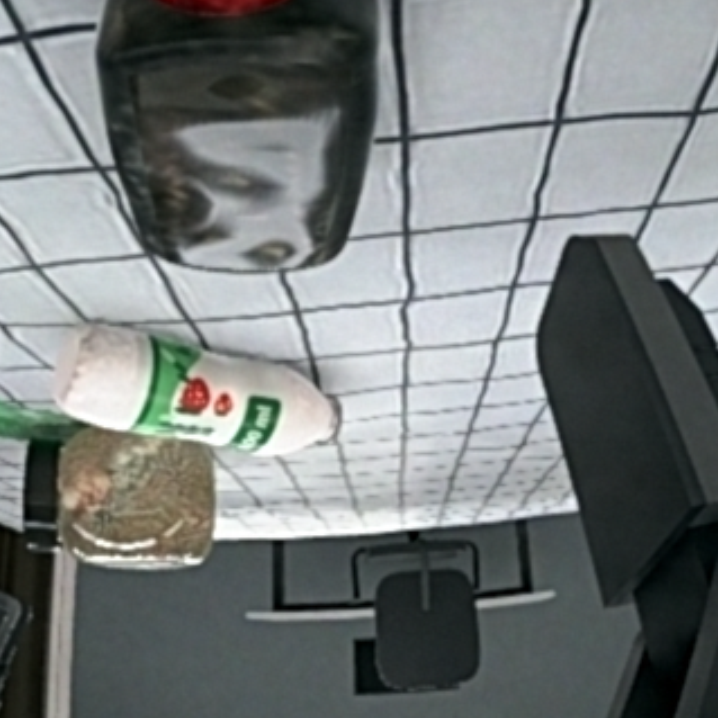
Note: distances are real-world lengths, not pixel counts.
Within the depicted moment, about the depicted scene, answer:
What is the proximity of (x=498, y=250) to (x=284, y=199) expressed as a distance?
11.2cm

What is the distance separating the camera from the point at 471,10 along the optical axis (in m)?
0.14

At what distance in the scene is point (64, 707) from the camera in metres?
1.03

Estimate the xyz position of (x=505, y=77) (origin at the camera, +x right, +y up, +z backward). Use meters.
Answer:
(0.033, 0.060, -0.159)

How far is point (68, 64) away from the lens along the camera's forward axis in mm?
143

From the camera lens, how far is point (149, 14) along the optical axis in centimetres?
10.2

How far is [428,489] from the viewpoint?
2.001 ft

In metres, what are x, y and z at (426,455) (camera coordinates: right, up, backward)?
(0.043, -0.063, -0.493)

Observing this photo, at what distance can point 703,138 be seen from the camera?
0.615 feet

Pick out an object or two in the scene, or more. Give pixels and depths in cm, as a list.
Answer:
- clear jar [118,514]: 35.6 cm
- black bottle [259,91]: 11.3 cm

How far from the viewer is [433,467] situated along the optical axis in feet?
1.73

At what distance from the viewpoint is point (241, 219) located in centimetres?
14.9

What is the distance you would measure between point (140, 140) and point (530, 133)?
100mm
